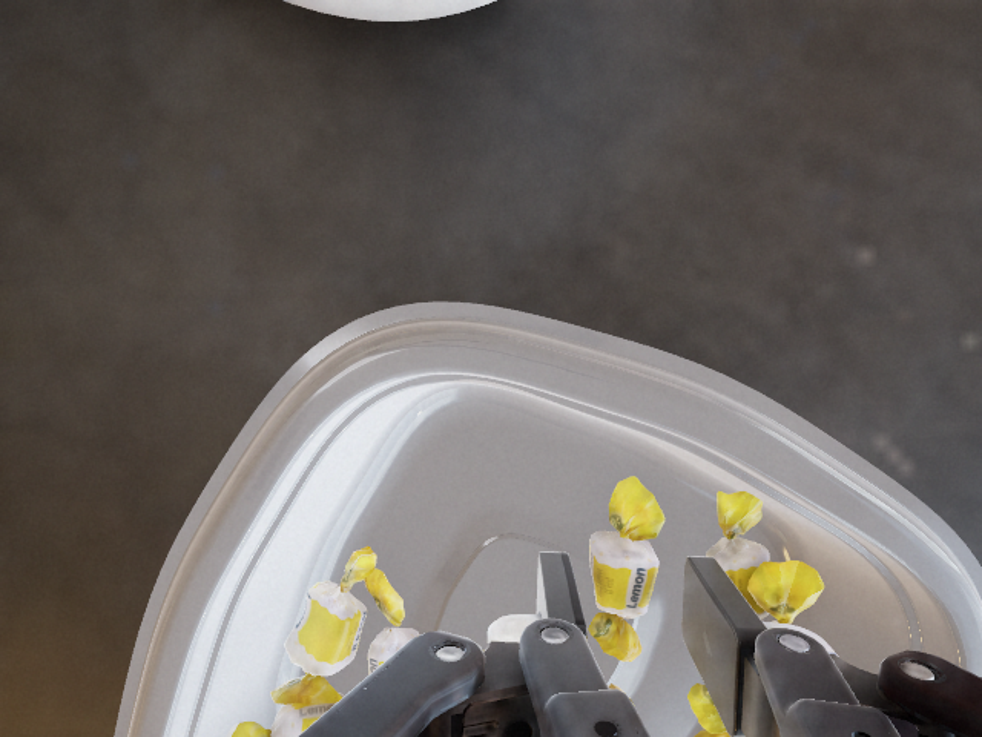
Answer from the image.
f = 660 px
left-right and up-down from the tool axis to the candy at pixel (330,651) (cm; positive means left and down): (7.6, 2.4)
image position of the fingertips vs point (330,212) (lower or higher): lower
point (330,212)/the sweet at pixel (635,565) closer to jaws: sweet at pixel (635,565)
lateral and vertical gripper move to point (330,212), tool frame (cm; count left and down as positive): (7.7, -9.3)
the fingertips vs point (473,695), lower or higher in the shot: higher
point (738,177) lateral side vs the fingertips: right
